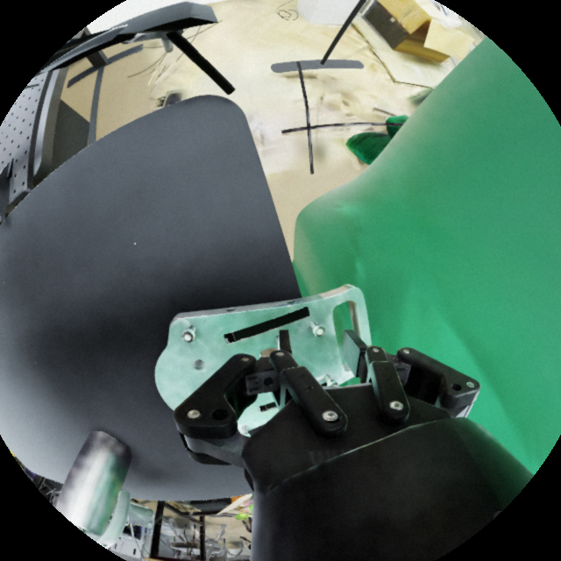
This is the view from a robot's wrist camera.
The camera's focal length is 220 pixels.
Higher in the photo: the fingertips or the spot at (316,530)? The fingertips.
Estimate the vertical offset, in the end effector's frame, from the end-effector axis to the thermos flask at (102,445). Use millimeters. Down by 233 millimetres.
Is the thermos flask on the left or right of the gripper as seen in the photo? Left.
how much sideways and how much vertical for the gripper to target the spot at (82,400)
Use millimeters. Left by 355 millimetres, down by 160 millimetres.
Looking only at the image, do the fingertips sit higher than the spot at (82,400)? Yes.
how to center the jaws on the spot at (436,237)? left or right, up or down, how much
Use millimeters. Right by 200 millimetres, up by 92 millimetres.
